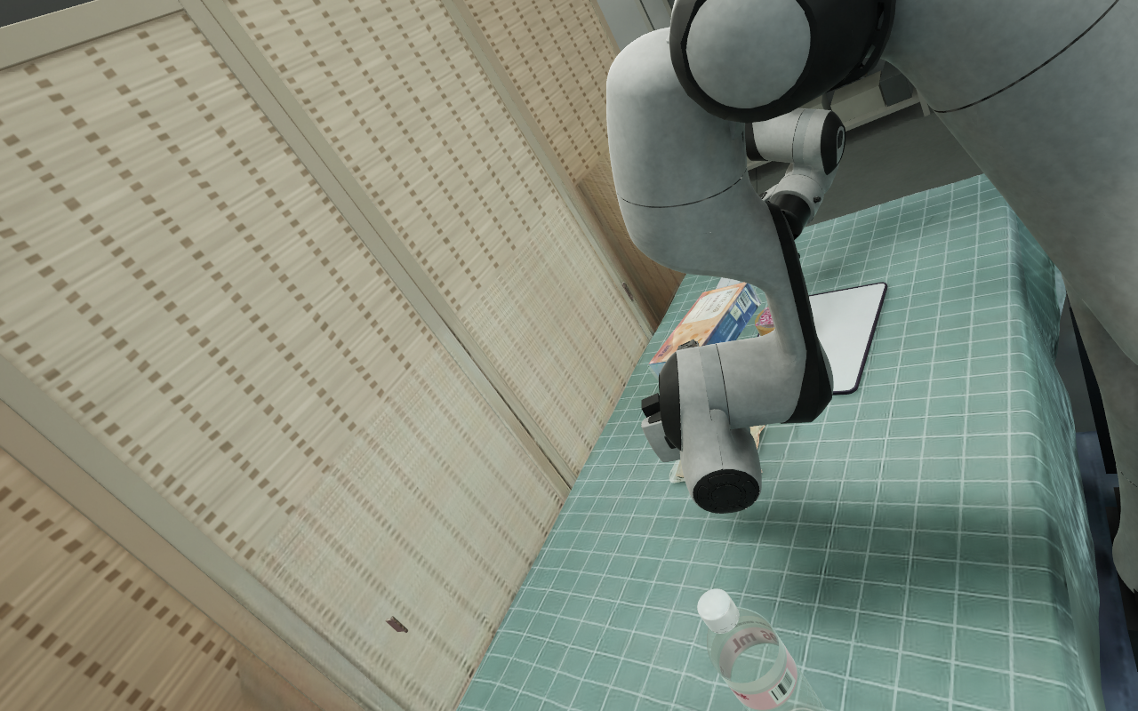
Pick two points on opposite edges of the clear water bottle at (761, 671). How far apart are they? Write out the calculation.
Actual size ≈ 6.3 cm
Opposite edges: (732, 691), (789, 654)
Size in the image = √((789 − 732)² + (691 − 654)²) = 68 px
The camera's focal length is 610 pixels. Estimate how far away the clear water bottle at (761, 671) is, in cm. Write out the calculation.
Distance from the camera = focal length × actual size ÷ size in the image = 610 × 6.3 ÷ 68 = 56.5 cm
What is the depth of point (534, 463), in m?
1.123
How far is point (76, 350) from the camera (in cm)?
64.7
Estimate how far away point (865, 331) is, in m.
1.062
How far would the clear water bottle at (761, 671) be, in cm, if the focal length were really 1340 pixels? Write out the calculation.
Distance from the camera = focal length × actual size ÷ size in the image = 1340 × 6.3 ÷ 68 = 124.1 cm
